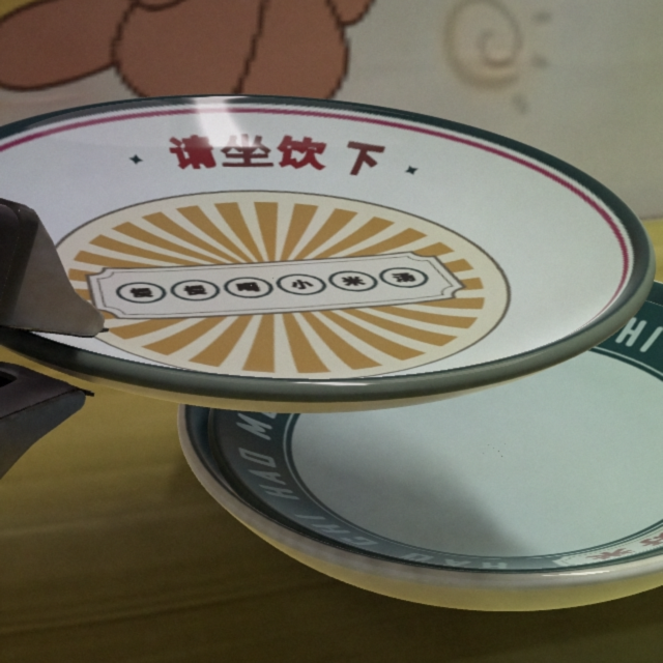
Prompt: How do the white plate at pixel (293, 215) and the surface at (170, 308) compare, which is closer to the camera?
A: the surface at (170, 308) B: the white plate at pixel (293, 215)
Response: A

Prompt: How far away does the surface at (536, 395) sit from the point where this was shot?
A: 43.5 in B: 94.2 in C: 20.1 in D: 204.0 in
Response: C

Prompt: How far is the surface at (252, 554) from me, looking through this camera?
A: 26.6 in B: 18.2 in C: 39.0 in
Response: B

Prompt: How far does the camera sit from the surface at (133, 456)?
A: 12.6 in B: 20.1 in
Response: B

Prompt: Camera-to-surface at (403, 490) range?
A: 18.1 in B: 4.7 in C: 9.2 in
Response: A

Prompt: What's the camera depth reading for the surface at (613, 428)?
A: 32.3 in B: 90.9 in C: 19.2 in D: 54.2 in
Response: C

